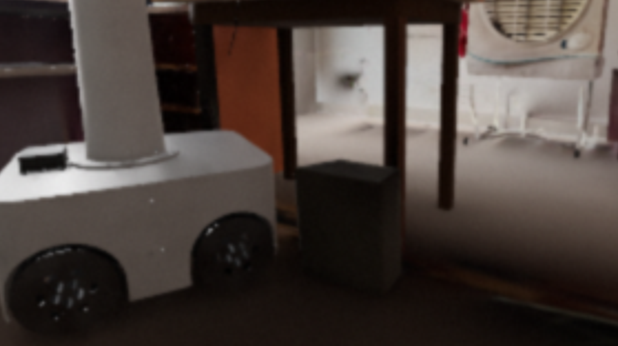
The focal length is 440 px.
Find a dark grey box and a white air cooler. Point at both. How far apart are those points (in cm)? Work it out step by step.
Dark grey box: pixel (353, 220), depth ≈ 106.2 cm
White air cooler: pixel (561, 12), depth ≈ 231.0 cm
Difference across the image ≈ 134.7 cm
Depth difference = 231.0 - 106.2 = 124.8 cm
Distance = √(difference across the image² + depth difference²) = √(134.7² + 124.8²) = 183.6 cm
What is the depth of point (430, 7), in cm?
128.6
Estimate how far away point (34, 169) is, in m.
1.017
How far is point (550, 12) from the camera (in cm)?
233.9
